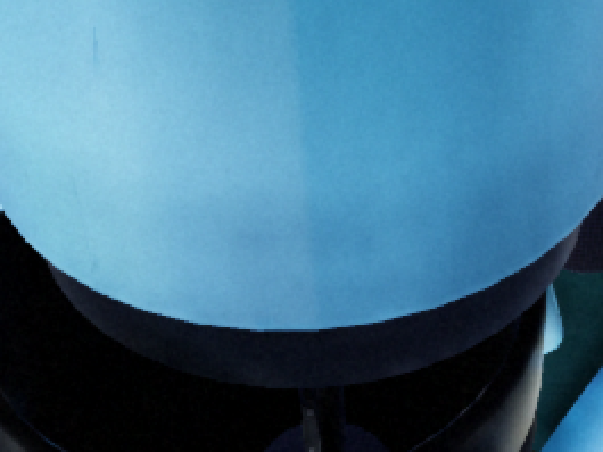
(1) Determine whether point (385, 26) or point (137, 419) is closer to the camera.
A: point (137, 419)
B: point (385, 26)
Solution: B
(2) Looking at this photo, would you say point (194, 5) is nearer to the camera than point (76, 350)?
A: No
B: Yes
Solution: B
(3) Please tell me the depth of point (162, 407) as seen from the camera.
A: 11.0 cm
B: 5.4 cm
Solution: A
